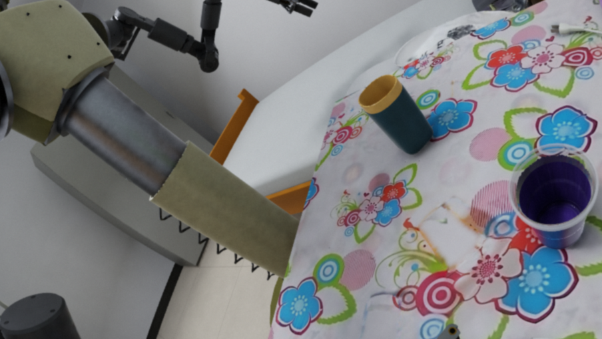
Q1. width of the dark teal cup at (405, 115)?
[A] 3.4 centimeters [B] 1.9 centimeters [C] 6.1 centimeters
A1. C

Q2. Please, the length of the dark teal cup at (405, 115)?
[A] 11.9 centimeters [B] 5.8 centimeters
A2. A

